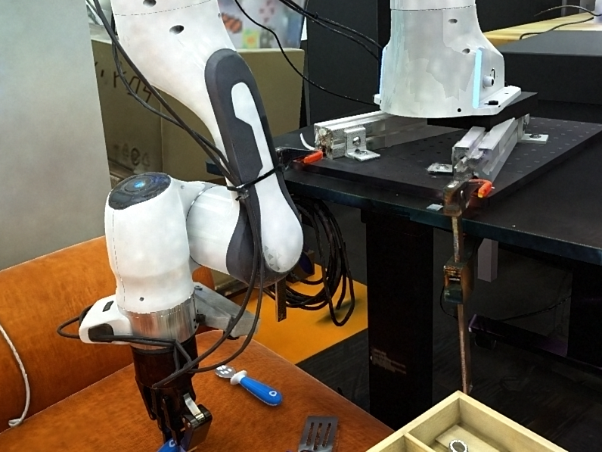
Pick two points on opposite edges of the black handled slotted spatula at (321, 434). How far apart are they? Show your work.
Real span ≈ 4.2 cm
Endpoints: (303, 431), (334, 437)
Span in the image = √((334 − 303)² + (437 − 431)²) = 32 px
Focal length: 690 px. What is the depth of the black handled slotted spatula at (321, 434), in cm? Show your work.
Depth = focal length × real span ÷ span in the image = 690 × 4.2 ÷ 32 = 90.6 cm
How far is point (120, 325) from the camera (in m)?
0.75
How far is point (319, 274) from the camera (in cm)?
233.0
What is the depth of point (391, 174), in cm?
89.1
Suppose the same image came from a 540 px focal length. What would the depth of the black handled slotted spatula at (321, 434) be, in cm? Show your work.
Depth = focal length × real span ÷ span in the image = 540 × 4.2 ÷ 32 = 70.9 cm
